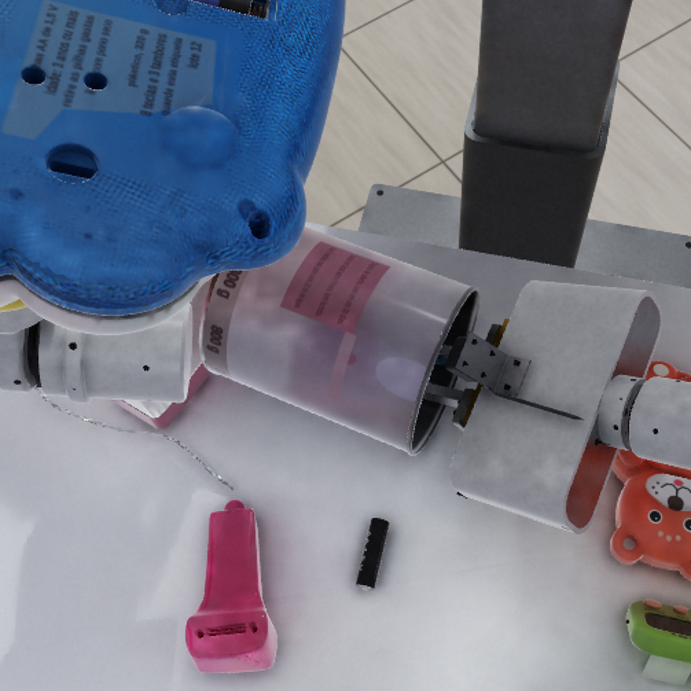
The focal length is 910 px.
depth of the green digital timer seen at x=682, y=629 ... 57.7 centimetres
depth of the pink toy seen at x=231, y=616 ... 59.8 centimetres
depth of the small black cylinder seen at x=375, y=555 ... 64.2 centimetres
